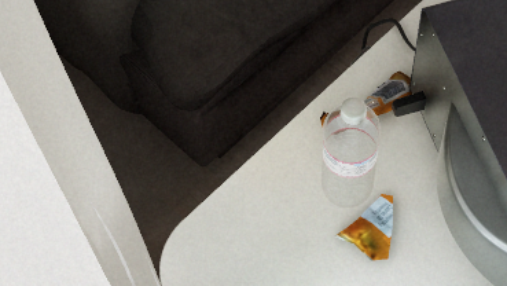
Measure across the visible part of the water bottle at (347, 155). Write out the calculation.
Physical span ≈ 6.3 cm
Opposite edges: (321, 154), (377, 157)
Span in pixels = √((377 − 321)² + (157 − 154)²) = 56 px
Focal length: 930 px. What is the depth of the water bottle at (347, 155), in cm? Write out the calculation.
Depth = focal length × physical span ÷ span in pixels = 930 × 6.3 ÷ 56 = 104.6 cm
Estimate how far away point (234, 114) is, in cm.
182.1
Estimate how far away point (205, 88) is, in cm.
159.5
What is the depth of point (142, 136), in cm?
200.4
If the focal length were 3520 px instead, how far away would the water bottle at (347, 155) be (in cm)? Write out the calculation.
Depth = focal length × physical span ÷ span in pixels = 3520 × 6.3 ÷ 56 = 396.0 cm
